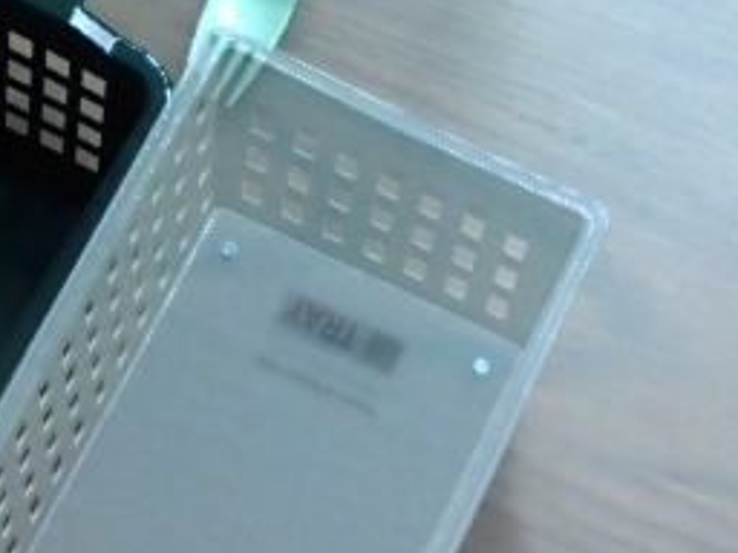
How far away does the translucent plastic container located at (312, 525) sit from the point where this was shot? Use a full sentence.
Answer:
The distance from the camera to the translucent plastic container located at (312, 525) is 41 inches.
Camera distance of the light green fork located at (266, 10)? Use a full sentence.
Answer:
The light green fork located at (266, 10) sits 43 inches from the camera.
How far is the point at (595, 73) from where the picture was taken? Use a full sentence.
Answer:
The camera is separated from the point at (595, 73) by 43 inches.
